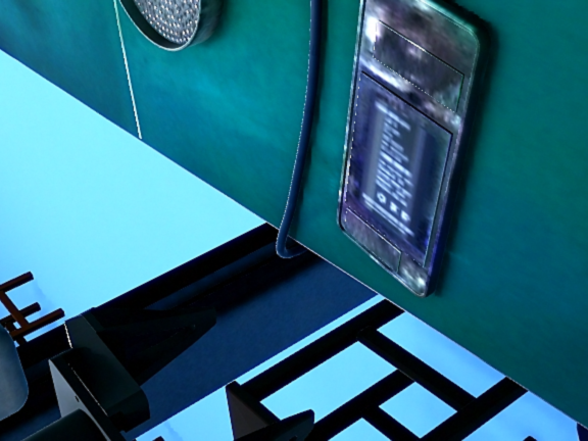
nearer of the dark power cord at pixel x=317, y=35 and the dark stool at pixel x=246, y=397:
the dark power cord
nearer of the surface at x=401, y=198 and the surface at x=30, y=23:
the surface at x=401, y=198
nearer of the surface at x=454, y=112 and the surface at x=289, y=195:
the surface at x=454, y=112
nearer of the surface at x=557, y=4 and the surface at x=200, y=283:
the surface at x=557, y=4
